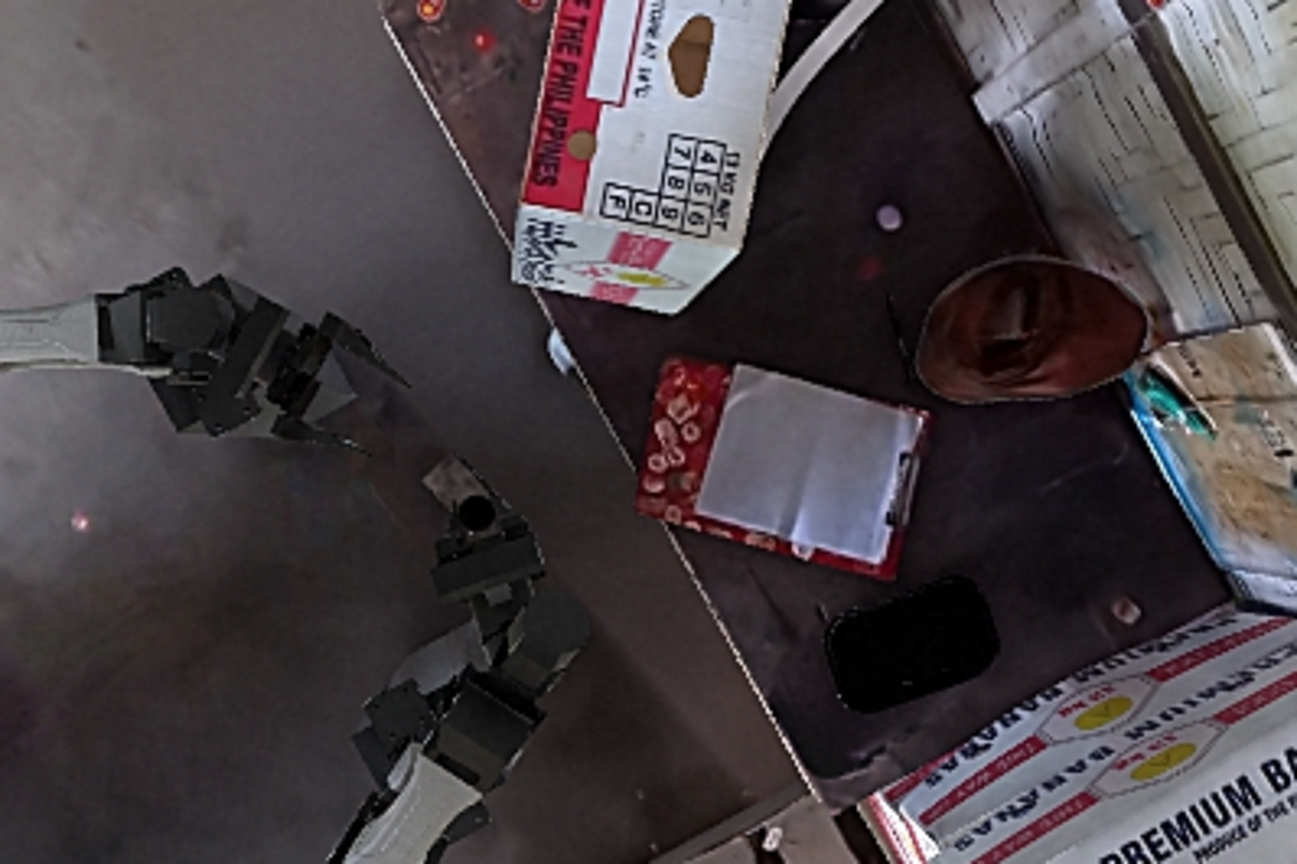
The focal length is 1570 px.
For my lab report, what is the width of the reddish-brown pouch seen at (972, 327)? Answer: Around 0.17 meters across.
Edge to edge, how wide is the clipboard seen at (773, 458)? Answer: 0.21 meters
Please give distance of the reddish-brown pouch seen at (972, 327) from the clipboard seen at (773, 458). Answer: 0.29 meters or so.
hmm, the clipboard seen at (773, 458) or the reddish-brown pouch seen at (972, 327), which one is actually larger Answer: The clipboard comes out bigger.
